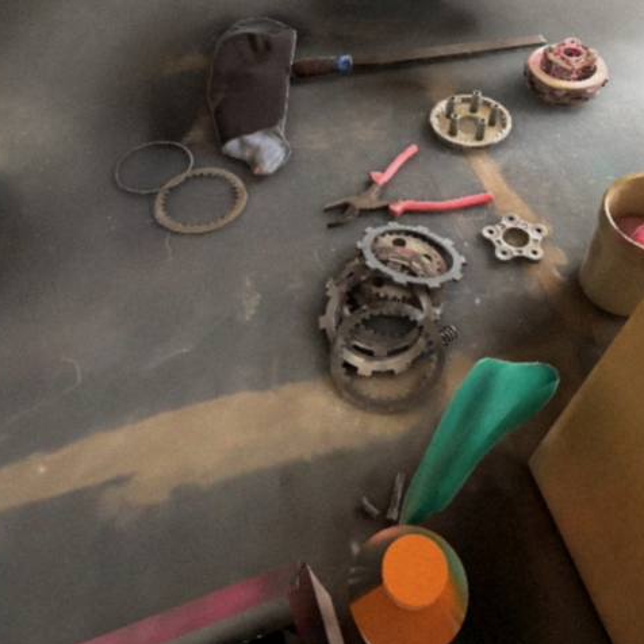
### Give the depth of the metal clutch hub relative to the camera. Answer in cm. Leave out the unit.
73.4

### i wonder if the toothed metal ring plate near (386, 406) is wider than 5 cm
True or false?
True

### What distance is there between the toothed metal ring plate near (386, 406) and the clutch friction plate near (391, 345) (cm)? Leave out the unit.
6.4

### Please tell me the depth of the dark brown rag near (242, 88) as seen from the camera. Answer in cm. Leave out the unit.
72.5

